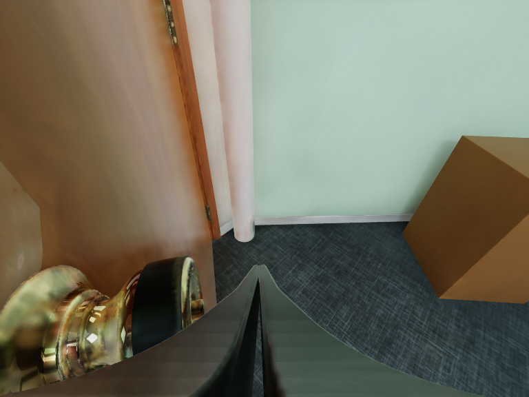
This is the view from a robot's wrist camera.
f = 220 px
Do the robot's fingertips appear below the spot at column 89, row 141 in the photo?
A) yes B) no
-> A
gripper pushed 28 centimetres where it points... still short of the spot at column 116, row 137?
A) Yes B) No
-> B
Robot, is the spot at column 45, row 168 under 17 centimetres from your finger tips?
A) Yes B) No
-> A
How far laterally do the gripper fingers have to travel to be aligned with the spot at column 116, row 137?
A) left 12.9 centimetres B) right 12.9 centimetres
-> A
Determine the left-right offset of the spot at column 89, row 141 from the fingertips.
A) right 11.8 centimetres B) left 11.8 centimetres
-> B
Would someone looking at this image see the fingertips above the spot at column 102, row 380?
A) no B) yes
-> B
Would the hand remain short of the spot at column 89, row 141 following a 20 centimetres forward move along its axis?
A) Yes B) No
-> B
